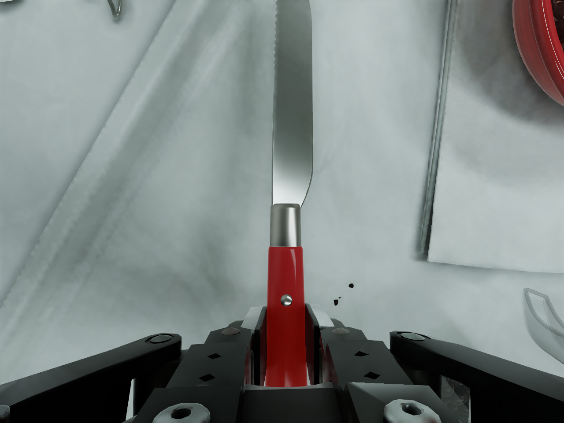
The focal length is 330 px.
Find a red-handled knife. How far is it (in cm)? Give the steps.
Location: (283, 241)
Edge pixels: (271, 193), (307, 194)
Span in the image = sqrt((307 - 271)**2 + (194 - 193)**2) = 36 px
True span ~ 1.5 cm
Distance from the camera = focal length * true span / span in the image = 330 * 1.5 / 36 = 13.8 cm
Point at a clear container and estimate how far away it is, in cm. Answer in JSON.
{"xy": [543, 330], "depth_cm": 15.8}
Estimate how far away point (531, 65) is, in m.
0.157
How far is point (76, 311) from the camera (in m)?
0.208
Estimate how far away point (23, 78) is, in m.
0.187
